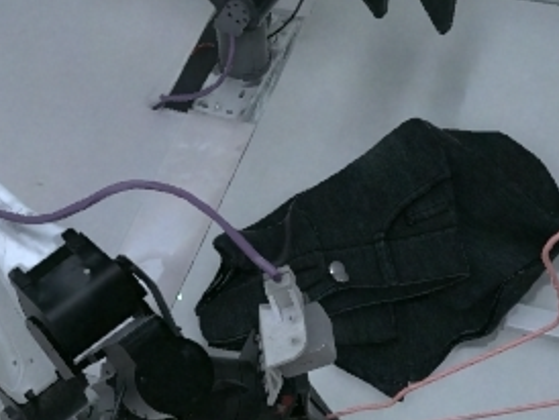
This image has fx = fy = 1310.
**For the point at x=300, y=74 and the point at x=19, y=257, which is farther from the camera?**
The point at x=300, y=74

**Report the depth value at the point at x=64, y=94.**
~6 feet

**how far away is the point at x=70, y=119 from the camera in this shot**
~6 feet

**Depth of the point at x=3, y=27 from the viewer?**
~6 feet

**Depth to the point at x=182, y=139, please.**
~6 feet

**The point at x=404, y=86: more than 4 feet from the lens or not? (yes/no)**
Yes

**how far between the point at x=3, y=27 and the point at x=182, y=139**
~1 foot

